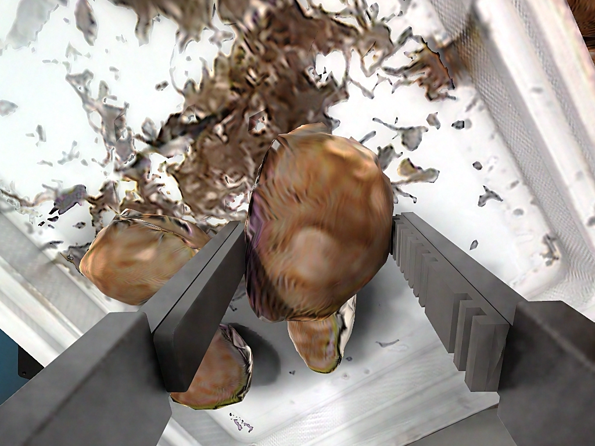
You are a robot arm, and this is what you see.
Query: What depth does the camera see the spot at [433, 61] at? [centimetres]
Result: approx. 14.2 centimetres
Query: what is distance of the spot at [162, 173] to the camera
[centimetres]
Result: approx. 16.8 centimetres
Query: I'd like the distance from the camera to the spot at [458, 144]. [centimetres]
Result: approx. 15.5 centimetres
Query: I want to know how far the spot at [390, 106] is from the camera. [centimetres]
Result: approx. 15.0 centimetres
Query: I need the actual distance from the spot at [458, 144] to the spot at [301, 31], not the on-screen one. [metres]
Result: approx. 0.096 metres
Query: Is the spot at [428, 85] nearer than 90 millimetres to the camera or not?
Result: no
